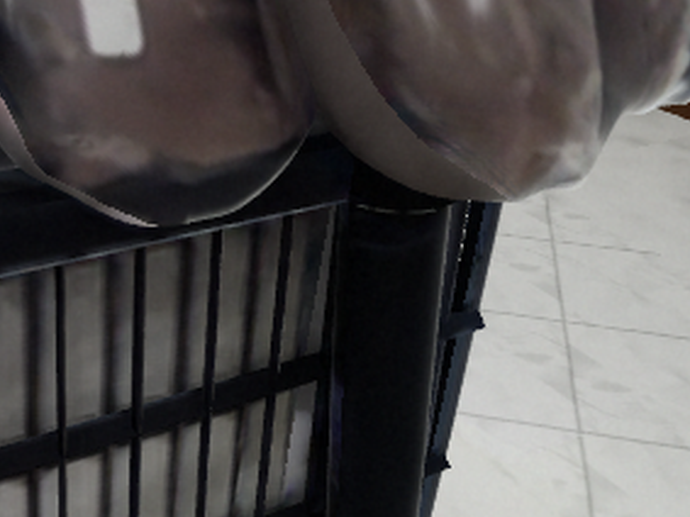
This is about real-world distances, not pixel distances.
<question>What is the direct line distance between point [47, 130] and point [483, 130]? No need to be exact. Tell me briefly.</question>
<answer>Straight line: 3 in.</answer>
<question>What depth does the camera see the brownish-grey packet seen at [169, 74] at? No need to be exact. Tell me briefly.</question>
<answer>Roughly 8 in.</answer>
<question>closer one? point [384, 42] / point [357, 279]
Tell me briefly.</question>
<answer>Going with point [384, 42].</answer>
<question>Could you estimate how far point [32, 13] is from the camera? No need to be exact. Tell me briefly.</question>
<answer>Around 8 in.</answer>
